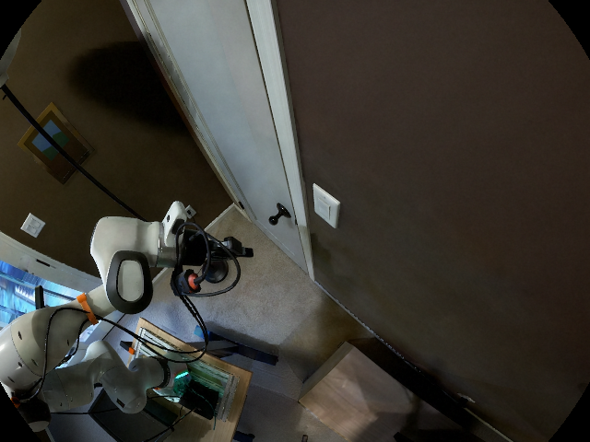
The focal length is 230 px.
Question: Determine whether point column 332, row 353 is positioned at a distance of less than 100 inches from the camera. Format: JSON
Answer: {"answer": true}

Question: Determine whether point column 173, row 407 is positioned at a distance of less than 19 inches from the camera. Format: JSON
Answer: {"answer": false}

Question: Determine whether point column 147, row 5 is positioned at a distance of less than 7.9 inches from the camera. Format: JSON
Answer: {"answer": false}

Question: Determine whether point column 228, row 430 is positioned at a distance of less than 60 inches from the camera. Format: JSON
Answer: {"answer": true}

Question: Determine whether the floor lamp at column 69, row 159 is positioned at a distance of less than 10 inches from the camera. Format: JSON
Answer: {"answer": false}

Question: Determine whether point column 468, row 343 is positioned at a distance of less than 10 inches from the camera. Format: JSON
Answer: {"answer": false}

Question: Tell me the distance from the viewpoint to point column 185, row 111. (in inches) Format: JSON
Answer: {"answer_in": 32.8}

